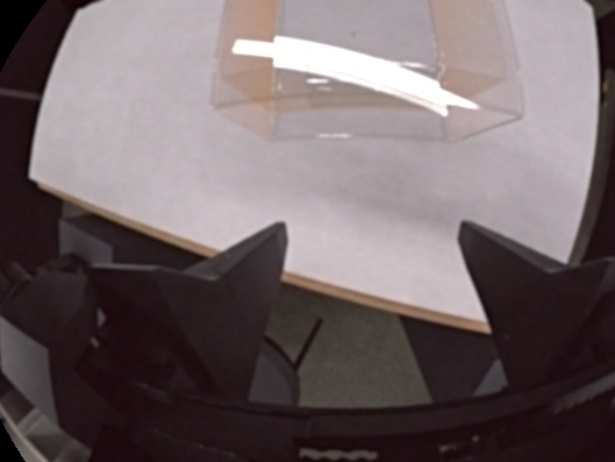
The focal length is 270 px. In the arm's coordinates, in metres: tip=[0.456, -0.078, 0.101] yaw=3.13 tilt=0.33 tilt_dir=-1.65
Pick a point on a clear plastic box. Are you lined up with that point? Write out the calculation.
Clear plastic box: pixel (328, 55)
Going straight down, the gripper lands at: (359, 209)
Gap right in the image ~ -0.019 m
Gap up in the image ~ 0.081 m
Image right, in the arm's axes = (cos(yaw), sin(yaw)) = (cos(3.13), sin(3.13)) = (-1.000, 0.012)
Image up, in the arm's axes = (-sin(yaw), cos(yaw)) = (-0.012, -1.000)
Move = gap right * image right + gap up * image up = -0.019 * (-1.000, 0.012) + 0.081 * (-0.012, -1.000) = (0.018, -0.081) m
New position = tip + move = (0.456, -0.078) + (0.018, -0.081) = (0.474, -0.159) m
Length of the move = sqrt(0.018**2 + (-0.081)**2) = 0.083 m
Lined up (within 0.02 m)? 0.083 >= 0.02, so no
